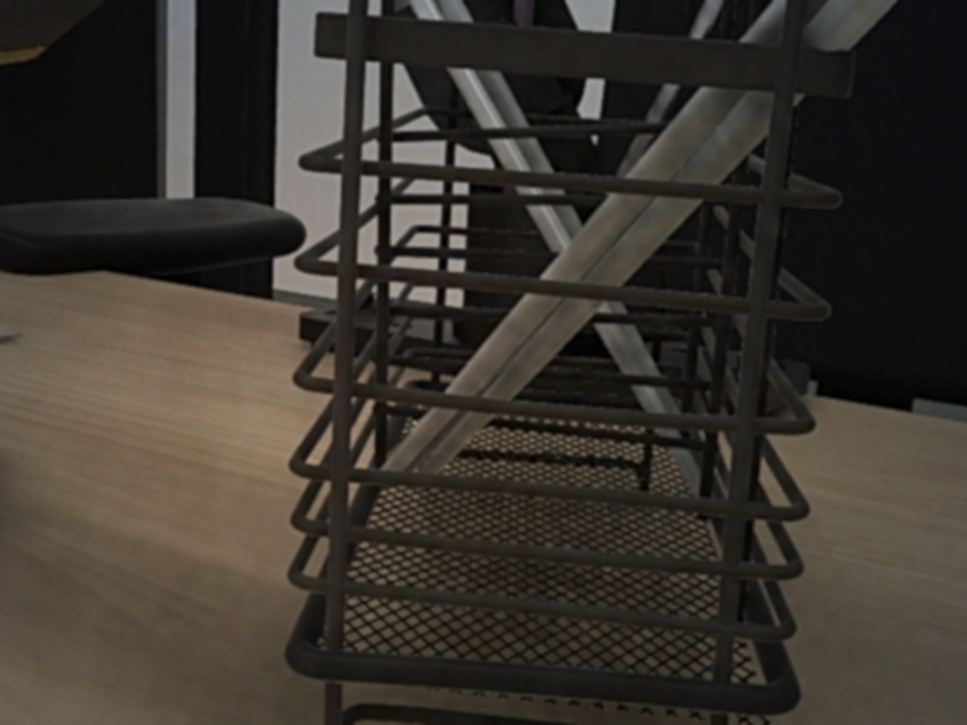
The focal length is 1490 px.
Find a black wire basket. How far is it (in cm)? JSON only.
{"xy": [763, 304], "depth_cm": 21.5}
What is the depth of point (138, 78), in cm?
220.0
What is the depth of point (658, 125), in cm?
30.2
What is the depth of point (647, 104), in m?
1.11
